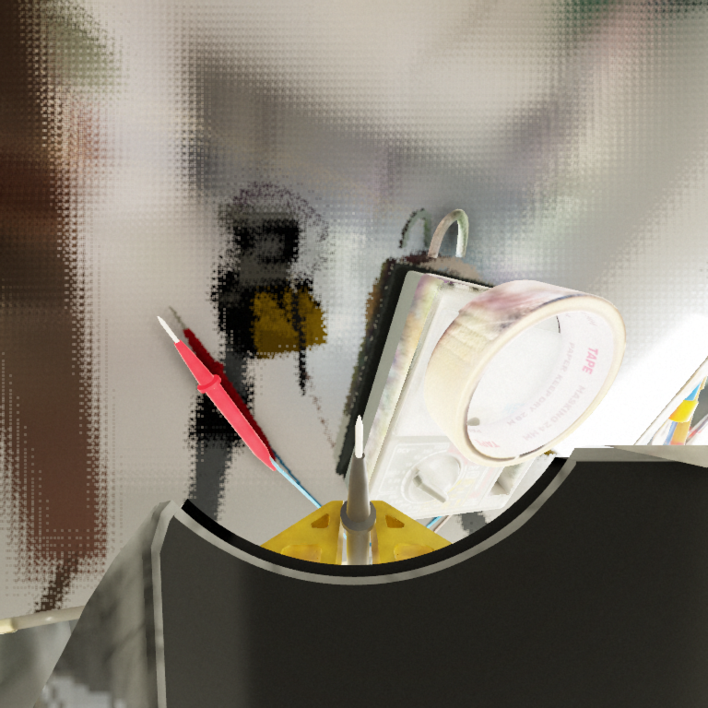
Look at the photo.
Compute the norm of the vector from the red multimeter probe near 201,375 to the black multimeter probe near 358,532.

9.8 cm

I want to know how far the masking tape roll near 495,311 is from the camera.

11.4 cm

Determine whether the black multimeter probe near 358,532 is located at a distance greater than 4 cm from the camera. Answer yes or no.

Yes

Need depth of the red multimeter probe near 201,375 from the camera.

13.2 cm

What depth does the camera see the surface at 182,462 at?

16.1 cm

